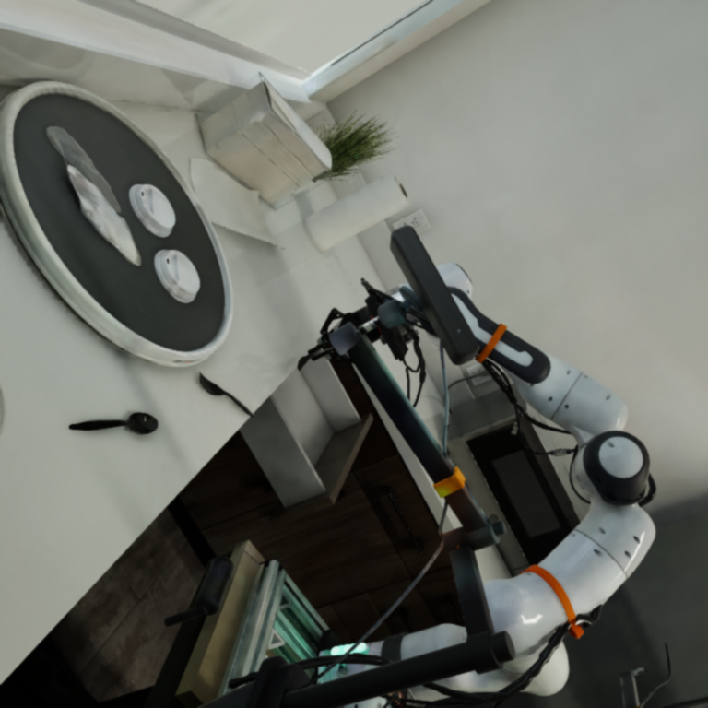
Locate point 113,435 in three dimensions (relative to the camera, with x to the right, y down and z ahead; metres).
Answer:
(-0.294, 0.100, 0.772)

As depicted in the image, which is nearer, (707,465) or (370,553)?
(370,553)

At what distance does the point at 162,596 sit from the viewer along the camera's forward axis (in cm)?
191.2

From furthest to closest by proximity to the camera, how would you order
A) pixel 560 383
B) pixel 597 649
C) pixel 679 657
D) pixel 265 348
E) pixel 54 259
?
pixel 597 649
pixel 679 657
pixel 265 348
pixel 560 383
pixel 54 259

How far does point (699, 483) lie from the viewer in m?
2.257

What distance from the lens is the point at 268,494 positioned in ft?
6.367

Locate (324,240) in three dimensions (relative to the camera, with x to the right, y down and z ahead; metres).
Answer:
(-0.083, -0.315, 1.749)

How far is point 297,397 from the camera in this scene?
63.54 inches

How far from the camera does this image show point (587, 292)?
2142mm

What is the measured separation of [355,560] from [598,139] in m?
1.523

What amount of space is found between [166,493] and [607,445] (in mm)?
696

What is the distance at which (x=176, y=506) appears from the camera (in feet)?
6.988

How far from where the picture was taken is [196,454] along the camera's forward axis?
902 millimetres

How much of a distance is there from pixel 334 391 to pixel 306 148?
0.620m

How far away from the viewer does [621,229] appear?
2059 millimetres

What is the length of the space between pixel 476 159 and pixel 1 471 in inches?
71.55

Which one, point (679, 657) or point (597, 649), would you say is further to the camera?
point (597, 649)
